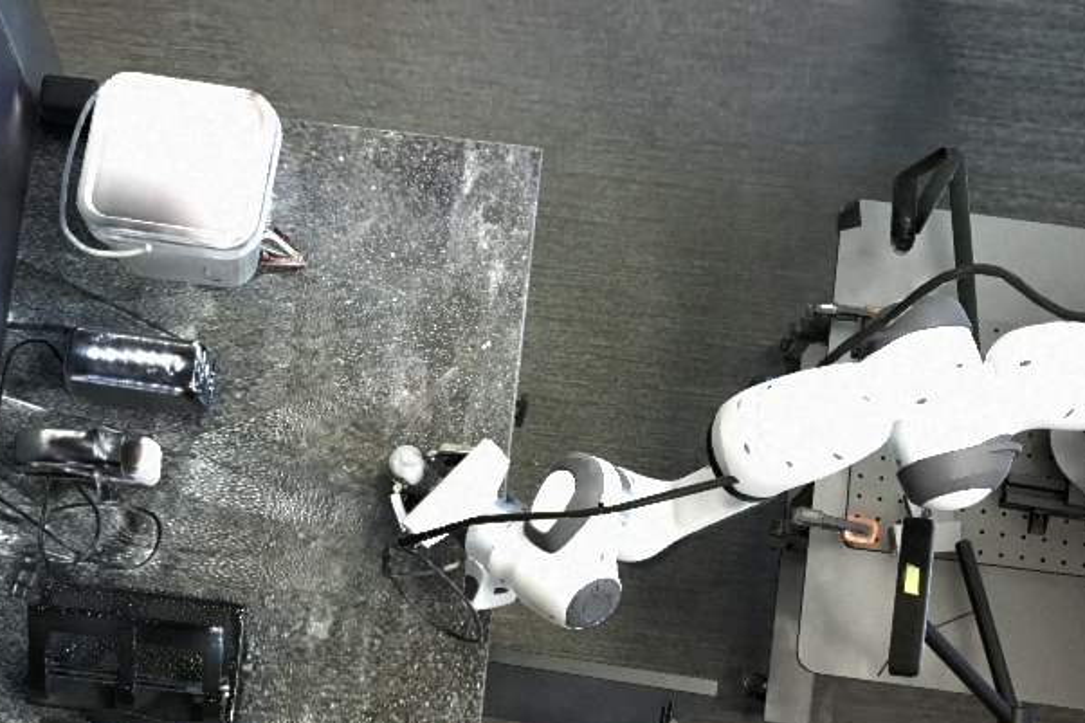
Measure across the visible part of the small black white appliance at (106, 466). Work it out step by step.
Physical span ≈ 17.0 cm
Edge pixels: (12, 458), (160, 471)
Span in pixels = √((160 - 12)² + (471 - 458)²) = 149 px
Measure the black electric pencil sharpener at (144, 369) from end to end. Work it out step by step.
Physical span ≈ 17.7 cm
Edge pixels: (64, 359), (214, 379)
Span in pixels = √((214 - 64)² + (379 - 359)²) = 151 px
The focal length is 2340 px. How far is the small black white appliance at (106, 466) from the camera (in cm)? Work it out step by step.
Depth = focal length × physical span / span in pixels = 2340 × 17.0 / 149 = 267.0 cm
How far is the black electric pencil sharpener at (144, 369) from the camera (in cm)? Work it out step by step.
Depth = focal length × physical span / span in pixels = 2340 × 17.7 / 151 = 274.3 cm
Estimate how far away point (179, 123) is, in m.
2.594
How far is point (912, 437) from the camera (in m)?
2.309
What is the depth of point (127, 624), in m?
2.594
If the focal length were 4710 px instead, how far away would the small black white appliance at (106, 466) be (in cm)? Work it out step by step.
Depth = focal length × physical span / span in pixels = 4710 × 17.0 / 149 = 537.4 cm
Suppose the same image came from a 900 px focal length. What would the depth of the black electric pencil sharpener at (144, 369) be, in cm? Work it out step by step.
Depth = focal length × physical span / span in pixels = 900 × 17.7 / 151 = 105.5 cm
